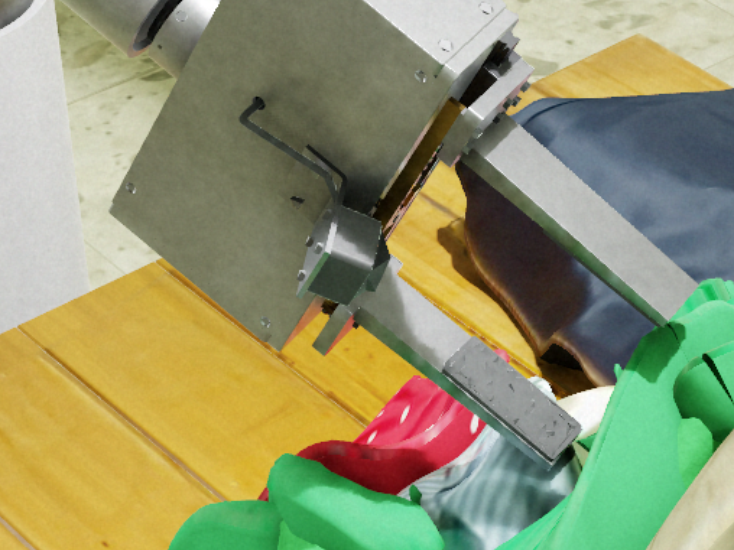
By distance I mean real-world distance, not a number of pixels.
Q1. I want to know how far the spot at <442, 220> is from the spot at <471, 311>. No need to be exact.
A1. 0.1 meters

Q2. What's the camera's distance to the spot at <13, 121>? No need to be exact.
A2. 1.9 meters

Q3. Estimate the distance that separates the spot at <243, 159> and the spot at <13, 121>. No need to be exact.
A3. 0.9 meters

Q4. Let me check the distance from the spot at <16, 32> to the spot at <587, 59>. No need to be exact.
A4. 0.4 meters

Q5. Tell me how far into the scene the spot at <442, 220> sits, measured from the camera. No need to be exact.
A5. 1.8 meters

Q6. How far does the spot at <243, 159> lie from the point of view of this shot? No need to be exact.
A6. 1.0 meters

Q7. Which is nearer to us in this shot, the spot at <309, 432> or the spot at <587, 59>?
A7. The spot at <309, 432>

